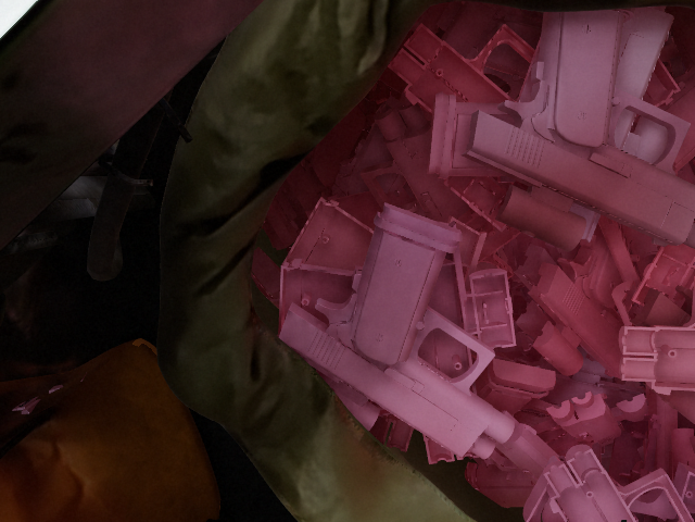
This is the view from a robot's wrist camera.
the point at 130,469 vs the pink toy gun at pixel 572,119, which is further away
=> point at 130,469
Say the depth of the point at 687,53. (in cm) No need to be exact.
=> 41
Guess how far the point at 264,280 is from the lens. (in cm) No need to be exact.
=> 41
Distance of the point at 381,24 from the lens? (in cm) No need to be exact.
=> 29
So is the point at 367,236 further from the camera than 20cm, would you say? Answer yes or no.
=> yes
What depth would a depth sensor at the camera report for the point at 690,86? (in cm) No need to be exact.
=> 40
